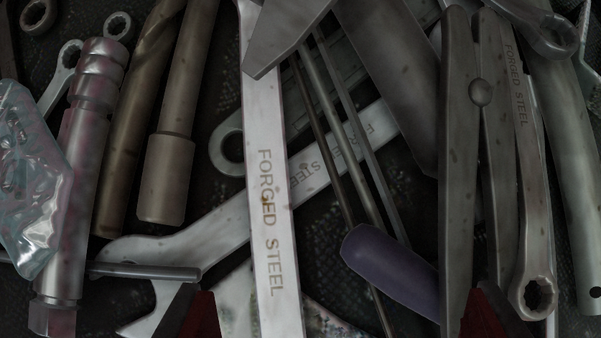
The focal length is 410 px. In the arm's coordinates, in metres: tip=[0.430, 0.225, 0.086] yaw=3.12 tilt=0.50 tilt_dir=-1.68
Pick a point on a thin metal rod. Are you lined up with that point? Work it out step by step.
Thin metal rod: at (371, 210)
Where the gripper would land: (322, 283)
Offset right in the picture ≈ 0.017 m
Offset up in the picture ≈ 0.026 m
Picture right, in the arm's axes = (cos(yaw), sin(yaw)) = (cos(3.12), sin(3.12)) = (-1.000, 0.022)
Picture up, in the arm's axes = (-sin(yaw), cos(yaw)) = (-0.022, -1.000)
Move = offset right * picture right + offset up * picture up = 0.017 * (-1.000, 0.022) + 0.026 * (-0.022, -1.000) = (-0.018, -0.026) m
Goal = tip + move = (0.430, 0.225) + (-0.018, -0.026) = (0.412, 0.199) m
Distance to move = sqrt((-0.018)^2 + (-0.026)^2) = 0.032 m
Lined up (within 0.02 m)? 0.032 >= 0.02, so no
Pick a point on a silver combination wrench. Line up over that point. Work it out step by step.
Silver combination wrench: at (286, 331)
Where the gripper would land: (322, 283)
Offset right in the picture ≈ -0.013 m
Offset up in the picture ≈ -0.015 m
Picture right, in the arm's axes = (cos(yaw), sin(yaw)) = (cos(3.12), sin(3.12)) = (-1.000, 0.022)
Picture up, in the arm's axes = (-sin(yaw), cos(yaw)) = (-0.022, -1.000)
Move = offset right * picture right + offset up * picture up = -0.013 * (-1.000, 0.022) + (-0.015) * (-0.022, -1.000) = (0.013, 0.015) m
Goal = tip + move = (0.430, 0.225) + (0.013, 0.015) = (0.443, 0.240) m
Distance to move = sqrt(0.013^2 + 0.015^2) = 0.01985 m
Lined up before the move (within 0.02 m)? 0.01985 < 0.02, so yes
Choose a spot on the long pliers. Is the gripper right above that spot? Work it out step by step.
Long pliers: at (486, 88)
Where the gripper would land: (322, 283)
Offset right in the picture ≈ 0.051 m
Offset up in the picture ≈ 0.063 m
Picture right, in the arm's axes = (cos(yaw), sin(yaw)) = (cos(3.12), sin(3.12)) = (-1.000, 0.022)
Picture up, in the arm's axes = (-sin(yaw), cos(yaw)) = (-0.022, -1.000)
Move = offset right * picture right + offset up * picture up = 0.051 * (-1.000, 0.022) + 0.063 * (-0.022, -1.000) = (-0.052, -0.062) m
Goal = tip + move = (0.430, 0.225) + (-0.052, -0.062) = (0.378, 0.163) m
Distance to move = sqrt((-0.052)^2 + (-0.062)^2) = 0.081 m
Lined up (within 0.02 m)? 0.081 >= 0.02, so no
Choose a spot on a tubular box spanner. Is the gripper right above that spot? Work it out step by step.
Tubular box spanner: at (561, 133)
Where the gripper would land: (322, 283)
Offset right in the picture ≈ 0.098 m
Offset up in the picture ≈ 0.055 m
Picture right, in the arm's axes = (cos(yaw), sin(yaw)) = (cos(3.12), sin(3.12)) = (-1.000, 0.022)
Picture up, in the arm's axes = (-sin(yaw), cos(yaw)) = (-0.022, -1.000)
Move = offset right * picture right + offset up * picture up = 0.098 * (-1.000, 0.022) + 0.055 * (-0.022, -1.000) = (-0.099, -0.053) m
Goal = tip + move = (0.430, 0.225) + (-0.099, -0.053) = (0.331, 0.172) m
Distance to move = sqrt((-0.099)^2 + (-0.053)^2) = 0.112 m
Lined up (within 0.02 m)? 0.112 >= 0.02, so no
